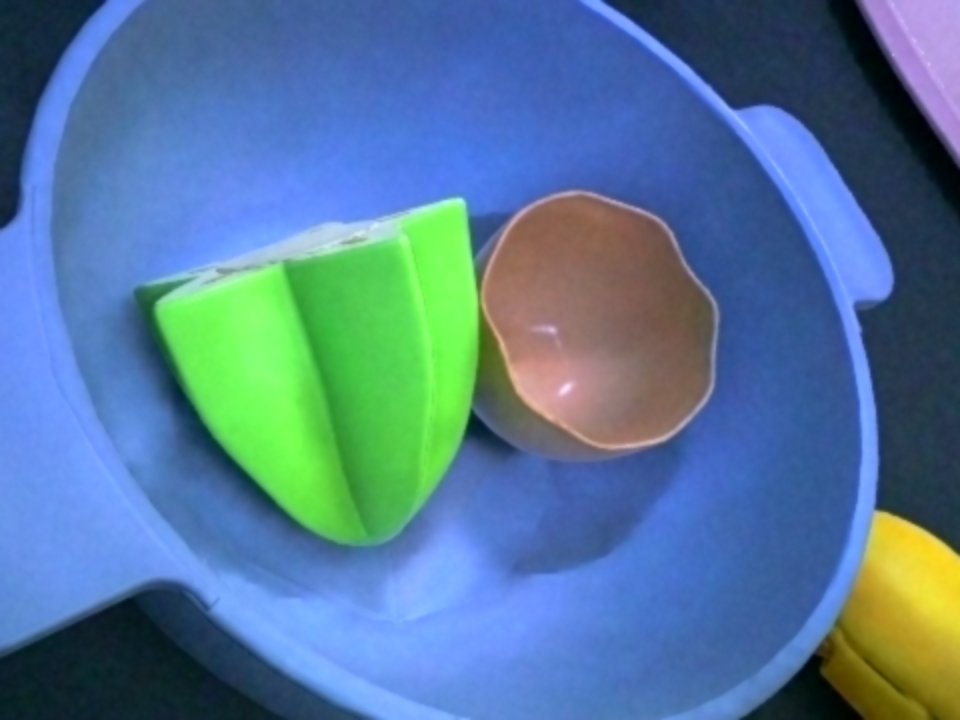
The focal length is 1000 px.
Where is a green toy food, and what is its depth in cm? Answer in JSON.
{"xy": [335, 319], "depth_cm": 12.6}
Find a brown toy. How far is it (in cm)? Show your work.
Pixel: (559, 335)
Opposite edges: (596, 194), (596, 462)
Size in pixels = 462 - 194 = 268 px
Actual size: about 4.5 cm
Distance from the camera = focal length * actual size / size in pixels = 1000 * 4.5 / 268 = 16.8 cm
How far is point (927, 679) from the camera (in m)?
0.17
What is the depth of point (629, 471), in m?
0.17
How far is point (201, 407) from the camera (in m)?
0.12
